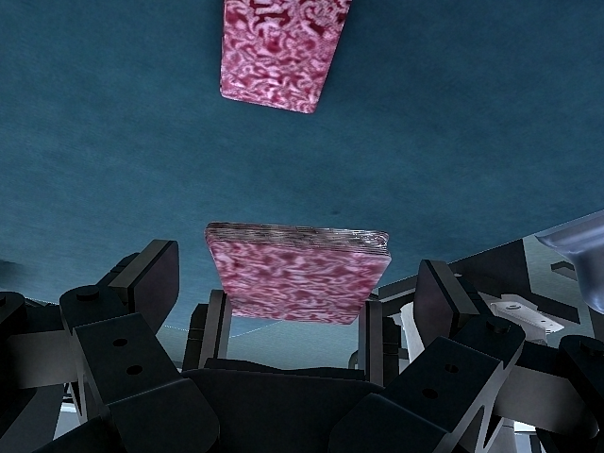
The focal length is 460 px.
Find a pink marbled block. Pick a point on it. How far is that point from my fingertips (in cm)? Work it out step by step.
Where the fingertips would meet: pixel (297, 271), depth: about 15.5 cm
Pink marbled block: pixel (305, 274), depth: about 16.0 cm
Ahead = object depth - fingertip depth = 16.0 - 15.5 = 0.5 cm
Right of the fingertips: about 0.3 cm
Down from the fingertips: about 0.1 cm
Distance = sqrt(ahead^2 + right^2 + down^2) = sqrt(0.5^2 + 0.3^2 + 0.1^2) = 0.6 cm
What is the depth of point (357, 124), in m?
0.303
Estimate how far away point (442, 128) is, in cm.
30.2
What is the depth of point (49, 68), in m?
0.276
